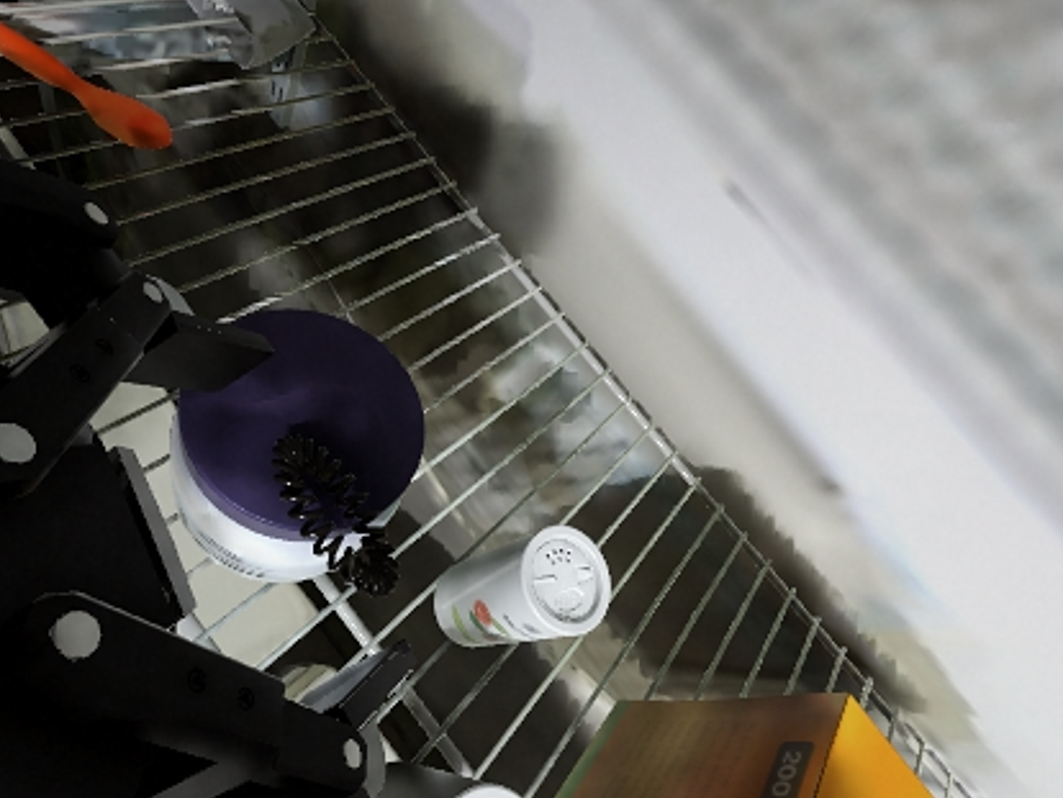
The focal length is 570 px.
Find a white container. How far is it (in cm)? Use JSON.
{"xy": [563, 599], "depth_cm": 22.2}
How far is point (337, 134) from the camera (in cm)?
53.0
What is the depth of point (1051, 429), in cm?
27.2
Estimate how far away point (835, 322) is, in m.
0.315
